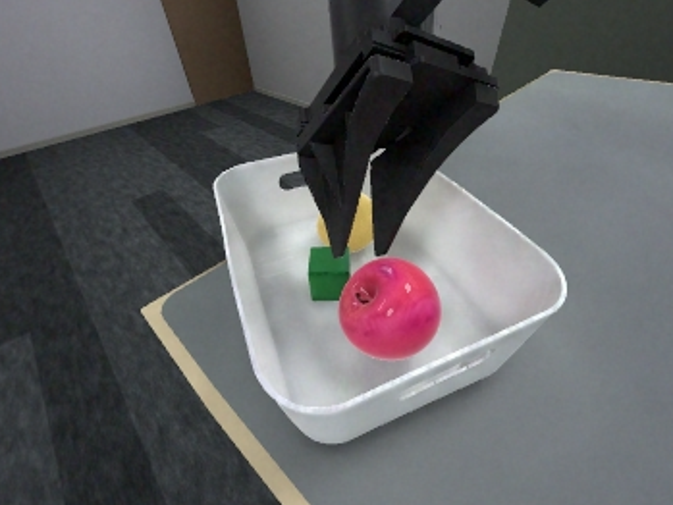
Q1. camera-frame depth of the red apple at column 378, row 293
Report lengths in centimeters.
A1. 22.2

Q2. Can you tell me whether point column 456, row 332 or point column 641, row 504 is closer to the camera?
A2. point column 641, row 504

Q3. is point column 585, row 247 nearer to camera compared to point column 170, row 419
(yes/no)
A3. Yes

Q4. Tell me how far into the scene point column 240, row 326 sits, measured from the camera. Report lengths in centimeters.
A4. 29.4

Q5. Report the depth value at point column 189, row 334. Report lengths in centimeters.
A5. 29.0

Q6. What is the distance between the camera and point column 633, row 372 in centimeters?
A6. 24.5

